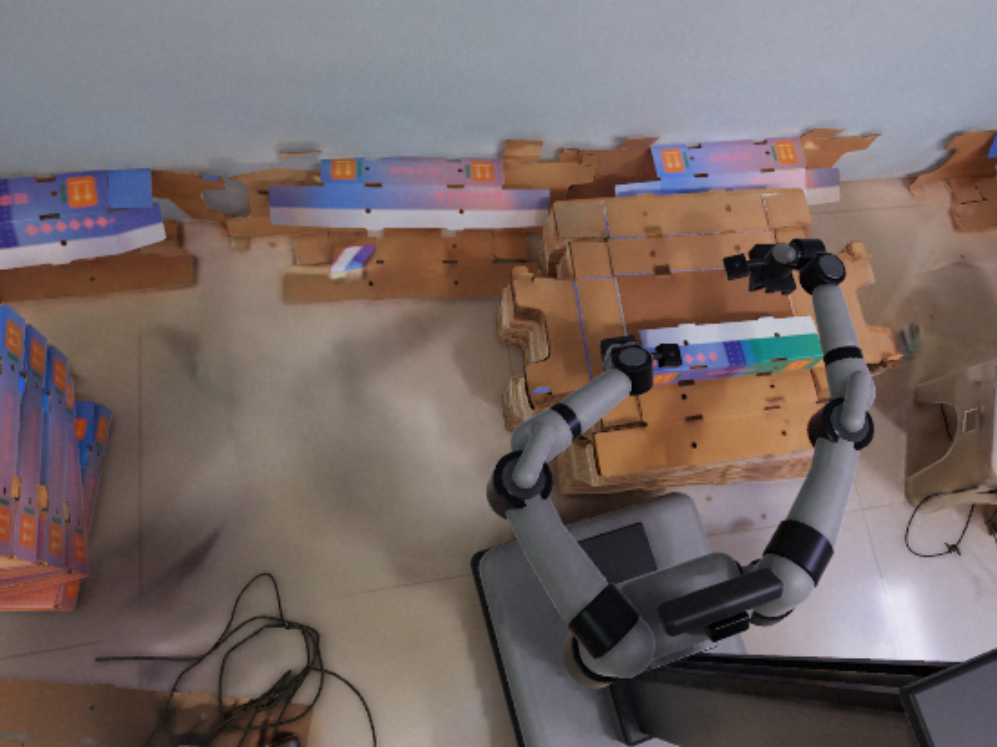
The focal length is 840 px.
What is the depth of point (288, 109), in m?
1.629
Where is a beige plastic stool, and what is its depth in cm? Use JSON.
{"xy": [996, 416], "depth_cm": 185.3}
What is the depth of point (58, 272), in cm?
185.0
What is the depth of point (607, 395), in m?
1.324
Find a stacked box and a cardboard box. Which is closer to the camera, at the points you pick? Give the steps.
Stacked box: at (53, 516), depth ≈ 145.3 cm
Cardboard box: at (377, 194), depth ≈ 180.5 cm
Depths: 145.3 < 180.5
Closer: stacked box
